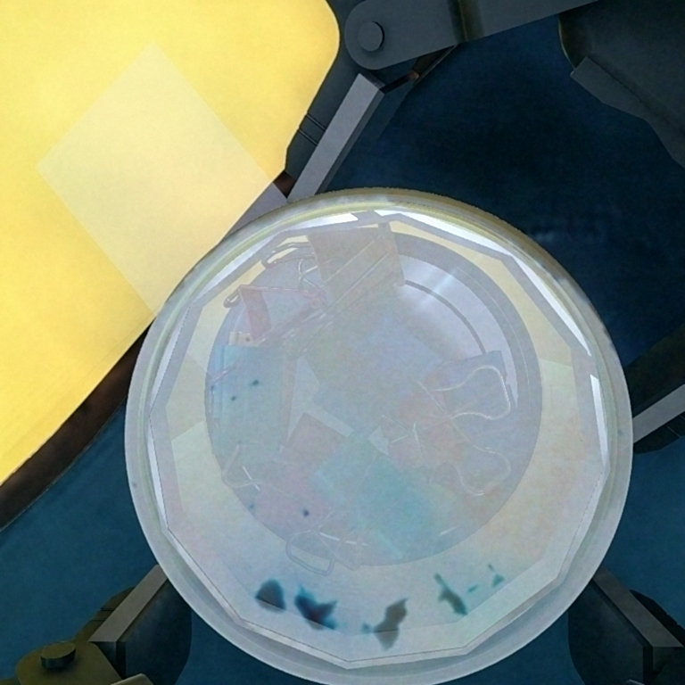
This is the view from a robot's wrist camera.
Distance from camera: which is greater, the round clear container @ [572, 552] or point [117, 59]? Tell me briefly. It would be point [117, 59].
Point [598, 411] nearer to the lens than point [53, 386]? yep
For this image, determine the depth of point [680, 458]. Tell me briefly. 18.6 cm or so.
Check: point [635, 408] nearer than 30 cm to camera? yep
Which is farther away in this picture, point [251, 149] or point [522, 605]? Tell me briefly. Point [251, 149] is more distant.
